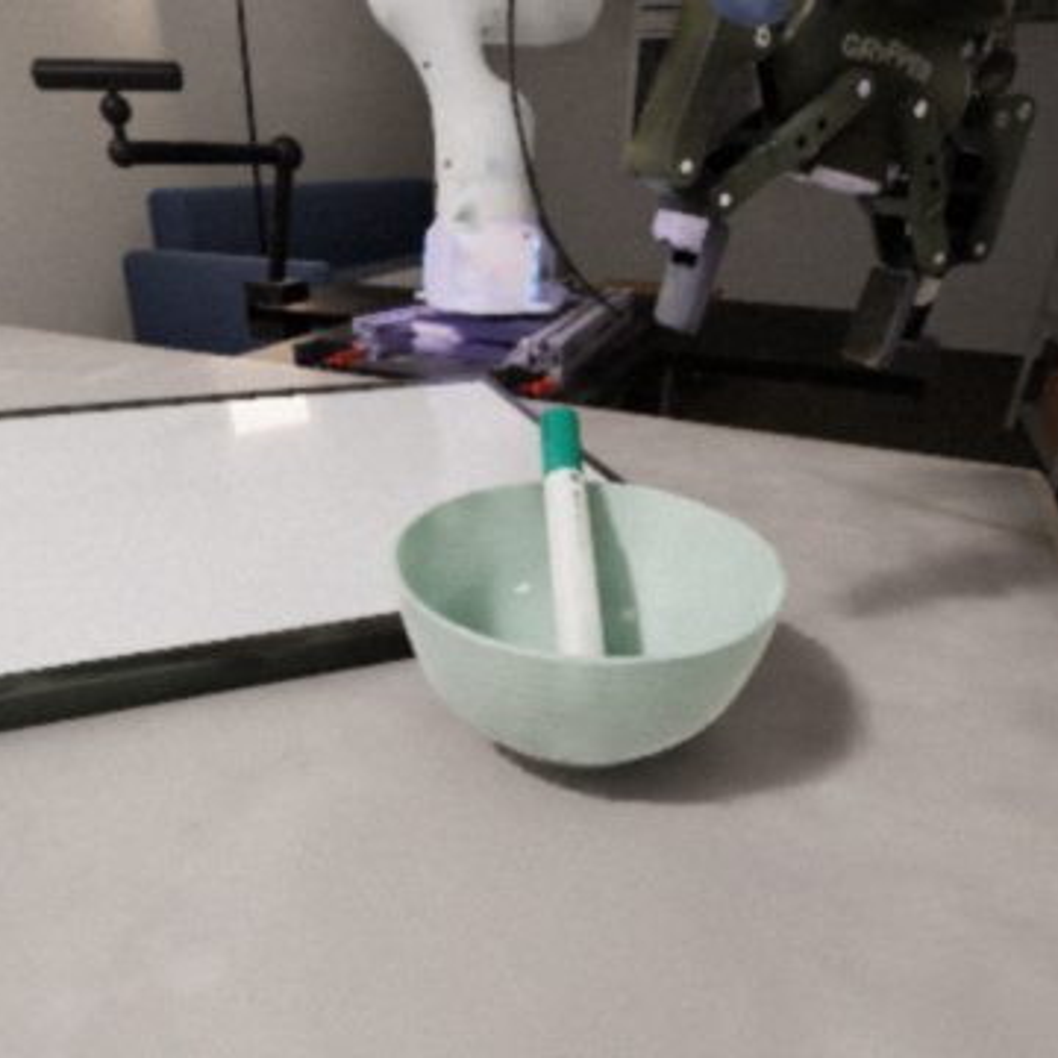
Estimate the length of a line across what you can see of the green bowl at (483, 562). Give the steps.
Actual size ≈ 12.4 cm
Edge pixels: (405, 623), (775, 623)
Size in the image = 775 - 405 = 370 px
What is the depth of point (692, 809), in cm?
29.2
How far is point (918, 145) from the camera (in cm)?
28.0
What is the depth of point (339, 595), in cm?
39.9
